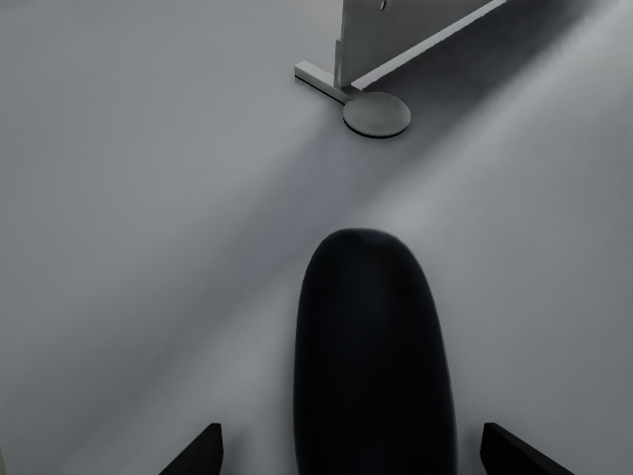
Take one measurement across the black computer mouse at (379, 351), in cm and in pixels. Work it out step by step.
True span ≈ 4.9 cm
Edge pixels: (294, 351), (446, 351)
Apparent span = 446 - 294 = 152 px
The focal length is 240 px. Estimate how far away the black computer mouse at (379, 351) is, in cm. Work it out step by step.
Depth = focal length × true span / apparent span = 240 × 4.9 / 152 = 7.7 cm
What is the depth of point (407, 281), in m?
0.080
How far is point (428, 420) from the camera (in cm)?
6.6
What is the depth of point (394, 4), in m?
0.163
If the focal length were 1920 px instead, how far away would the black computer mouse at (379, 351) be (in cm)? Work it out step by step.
Depth = focal length × true span / apparent span = 1920 × 4.9 / 152 = 61.9 cm
